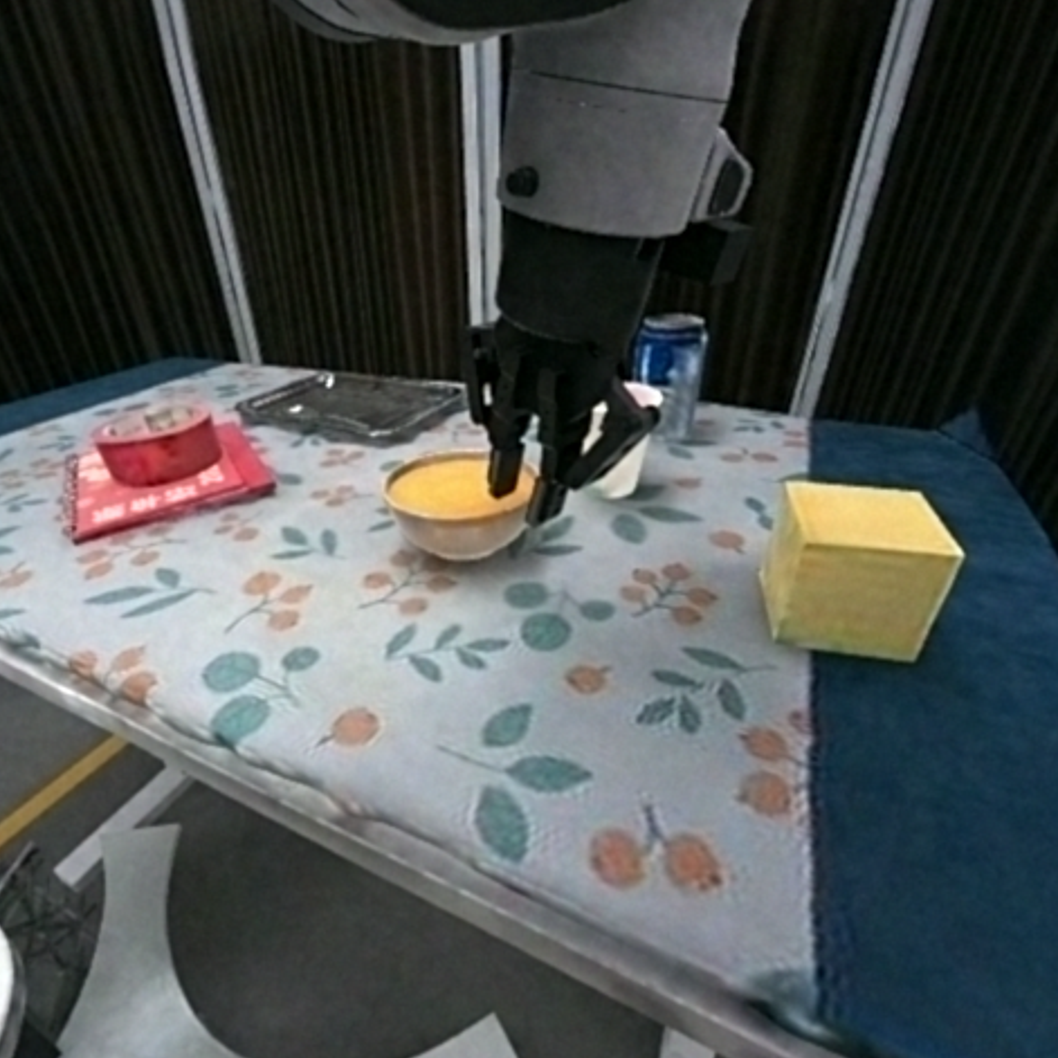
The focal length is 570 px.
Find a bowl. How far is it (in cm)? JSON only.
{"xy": [436, 535], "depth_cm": 38.0}
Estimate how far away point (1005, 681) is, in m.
0.296
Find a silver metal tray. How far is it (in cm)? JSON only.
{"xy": [351, 391], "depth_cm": 80.4}
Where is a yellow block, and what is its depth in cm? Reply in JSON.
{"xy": [847, 591], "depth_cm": 30.0}
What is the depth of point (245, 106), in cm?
87.7
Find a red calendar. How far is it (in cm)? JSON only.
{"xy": [97, 511], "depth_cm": 49.6}
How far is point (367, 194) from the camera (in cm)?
87.3
